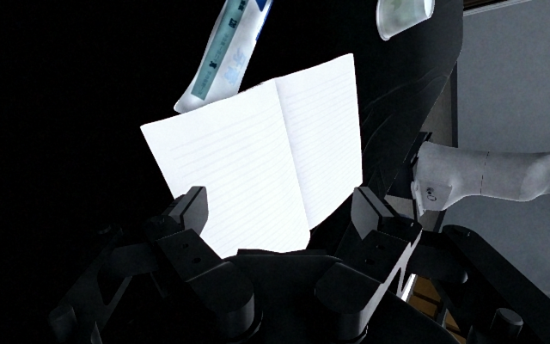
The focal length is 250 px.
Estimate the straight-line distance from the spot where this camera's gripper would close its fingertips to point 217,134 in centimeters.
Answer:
9.5

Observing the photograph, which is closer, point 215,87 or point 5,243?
point 5,243

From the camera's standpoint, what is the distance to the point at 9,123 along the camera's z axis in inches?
5.58

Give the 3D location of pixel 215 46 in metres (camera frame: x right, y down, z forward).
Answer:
(-0.049, -0.102, 0.206)

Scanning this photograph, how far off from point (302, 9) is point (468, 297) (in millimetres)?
313

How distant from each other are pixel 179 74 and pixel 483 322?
22.4 cm

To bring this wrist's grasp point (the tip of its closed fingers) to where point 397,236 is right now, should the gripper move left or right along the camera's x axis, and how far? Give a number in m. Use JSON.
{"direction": "right", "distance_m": 0.043}

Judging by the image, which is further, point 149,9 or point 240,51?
point 240,51

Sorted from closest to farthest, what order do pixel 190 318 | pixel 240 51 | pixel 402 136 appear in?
pixel 190 318, pixel 240 51, pixel 402 136

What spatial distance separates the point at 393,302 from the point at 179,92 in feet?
0.665

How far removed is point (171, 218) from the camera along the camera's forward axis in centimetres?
10.5

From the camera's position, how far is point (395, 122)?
537mm

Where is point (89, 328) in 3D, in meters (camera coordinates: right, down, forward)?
(-0.048, 0.041, 0.066)

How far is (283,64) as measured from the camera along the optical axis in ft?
0.928

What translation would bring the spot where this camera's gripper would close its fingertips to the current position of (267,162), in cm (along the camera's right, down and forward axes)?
(-1.0, -2.5, 10.3)

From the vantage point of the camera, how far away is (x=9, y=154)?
0.143 meters

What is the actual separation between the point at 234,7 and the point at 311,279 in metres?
0.216

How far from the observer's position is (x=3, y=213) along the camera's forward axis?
0.145 m

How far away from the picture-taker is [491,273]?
0.247 ft

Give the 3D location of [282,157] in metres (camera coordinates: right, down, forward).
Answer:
(0.008, -0.015, 0.274)

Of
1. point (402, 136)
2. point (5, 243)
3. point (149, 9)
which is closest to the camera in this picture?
point (5, 243)

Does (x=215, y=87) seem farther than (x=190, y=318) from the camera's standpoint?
Yes

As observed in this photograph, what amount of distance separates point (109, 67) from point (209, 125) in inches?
3.03

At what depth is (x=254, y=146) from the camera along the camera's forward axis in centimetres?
24.3

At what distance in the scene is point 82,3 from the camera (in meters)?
0.156

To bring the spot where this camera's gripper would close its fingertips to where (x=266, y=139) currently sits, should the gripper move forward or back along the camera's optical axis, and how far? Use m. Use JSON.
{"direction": "forward", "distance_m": 0.098}

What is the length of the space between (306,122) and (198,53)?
0.474 ft
